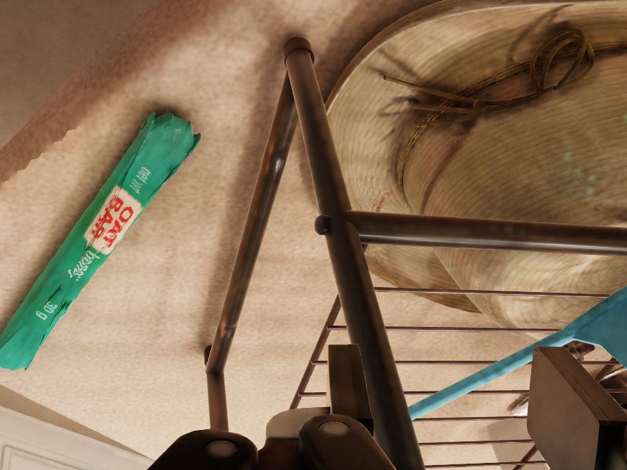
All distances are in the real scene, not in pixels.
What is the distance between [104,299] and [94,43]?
826mm

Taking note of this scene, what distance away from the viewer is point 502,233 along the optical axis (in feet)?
1.092

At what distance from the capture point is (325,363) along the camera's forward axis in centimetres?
38.8

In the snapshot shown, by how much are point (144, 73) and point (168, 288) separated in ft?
0.609

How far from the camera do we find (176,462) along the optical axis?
0.367 feet

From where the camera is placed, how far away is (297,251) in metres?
0.537

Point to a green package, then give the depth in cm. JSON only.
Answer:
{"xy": [70, 278], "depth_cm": 49.0}

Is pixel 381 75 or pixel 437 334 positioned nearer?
pixel 381 75

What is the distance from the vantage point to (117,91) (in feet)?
1.374

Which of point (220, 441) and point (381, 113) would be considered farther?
point (381, 113)

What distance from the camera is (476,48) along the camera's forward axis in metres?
0.426

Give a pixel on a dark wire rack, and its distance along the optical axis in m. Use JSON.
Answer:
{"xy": [342, 245], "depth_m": 0.301}

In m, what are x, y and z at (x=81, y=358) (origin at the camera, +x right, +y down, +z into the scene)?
(-0.184, 0.099, 0.589)

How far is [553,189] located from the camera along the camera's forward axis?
0.386 metres

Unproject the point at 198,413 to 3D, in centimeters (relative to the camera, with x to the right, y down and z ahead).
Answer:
(-10.5, 16.3, 67.5)

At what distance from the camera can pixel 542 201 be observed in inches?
15.24

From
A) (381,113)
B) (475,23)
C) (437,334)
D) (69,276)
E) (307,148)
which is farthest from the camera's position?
(437,334)

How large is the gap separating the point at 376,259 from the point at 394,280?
21 mm

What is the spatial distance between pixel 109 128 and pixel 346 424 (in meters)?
0.347
